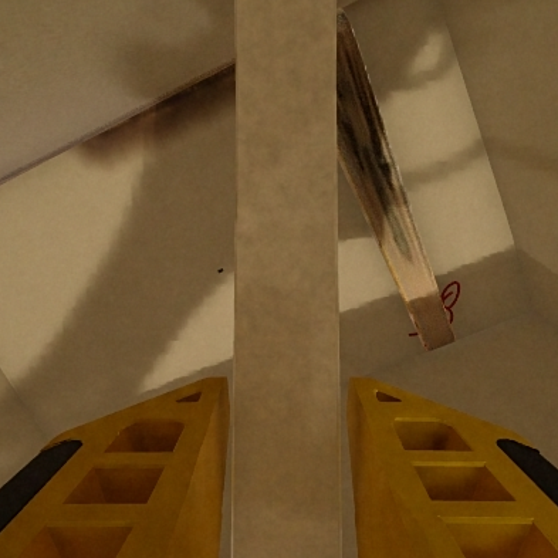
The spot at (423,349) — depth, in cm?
23 centimeters.
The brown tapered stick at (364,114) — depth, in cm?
17 centimeters.
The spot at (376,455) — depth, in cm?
6 centimeters.
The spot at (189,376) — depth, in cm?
25 centimeters.
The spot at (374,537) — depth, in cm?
6 centimeters.
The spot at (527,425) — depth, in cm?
16 centimeters.
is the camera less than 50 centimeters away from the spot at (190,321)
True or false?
True.
